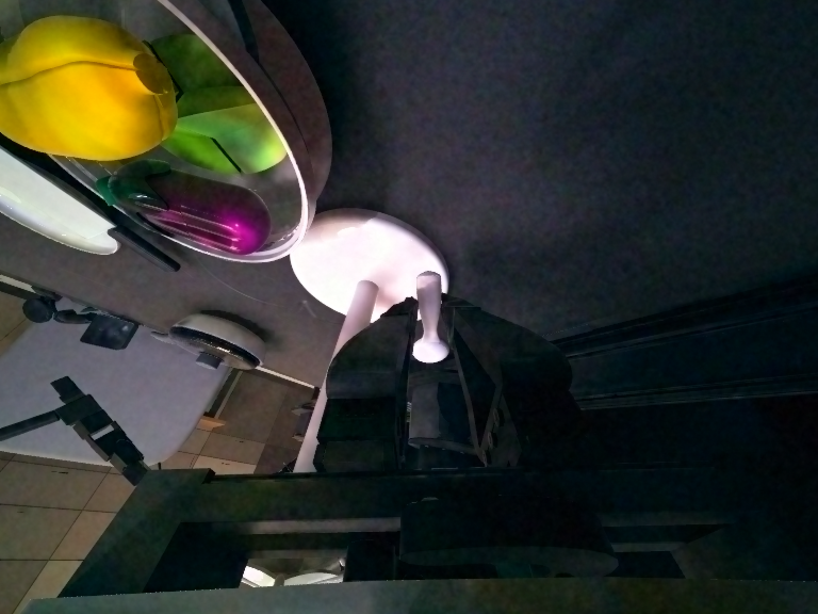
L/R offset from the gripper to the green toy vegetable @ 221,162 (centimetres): 10.6 to the left
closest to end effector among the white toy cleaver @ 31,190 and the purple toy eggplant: purple toy eggplant
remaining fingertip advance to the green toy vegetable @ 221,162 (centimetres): 2.9
